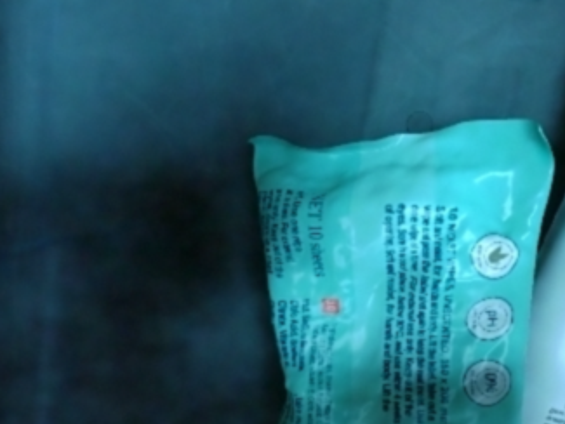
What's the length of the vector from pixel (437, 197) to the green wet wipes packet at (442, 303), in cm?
~2.7 cm
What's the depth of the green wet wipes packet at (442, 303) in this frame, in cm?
~11.1 cm
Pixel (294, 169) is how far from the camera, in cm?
~12.9 cm
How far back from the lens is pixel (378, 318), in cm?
~12.1 cm
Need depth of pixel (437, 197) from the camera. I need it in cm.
~10.9 cm
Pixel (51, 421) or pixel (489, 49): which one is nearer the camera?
Pixel (489, 49)
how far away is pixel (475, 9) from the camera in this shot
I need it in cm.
~12.9 cm
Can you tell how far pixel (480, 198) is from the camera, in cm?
~11.0 cm
